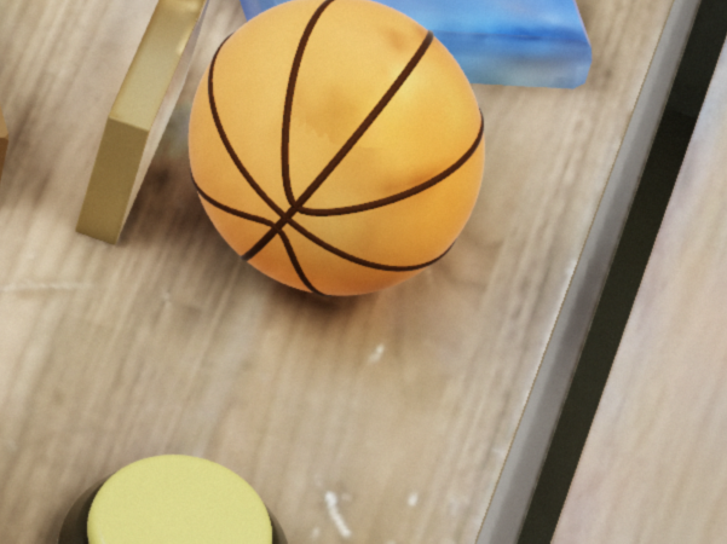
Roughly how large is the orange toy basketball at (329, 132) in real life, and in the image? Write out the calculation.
True span ≈ 11.8 cm
Edges: (268, 9), (404, 281)
Span in pixels = √((404 - 268)² + (281 - 9)²) = 304 px
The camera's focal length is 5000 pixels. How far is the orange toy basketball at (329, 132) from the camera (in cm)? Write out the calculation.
Depth = focal length · true span / span in pixels = 5000 · 11.8 / 304 = 194.1 cm
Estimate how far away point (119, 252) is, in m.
1.985
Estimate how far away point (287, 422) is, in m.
1.940
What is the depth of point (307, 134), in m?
1.903
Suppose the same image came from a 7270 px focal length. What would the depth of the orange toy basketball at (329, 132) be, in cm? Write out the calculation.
Depth = focal length · true span / span in pixels = 7270 · 11.8 / 304 = 282.2 cm
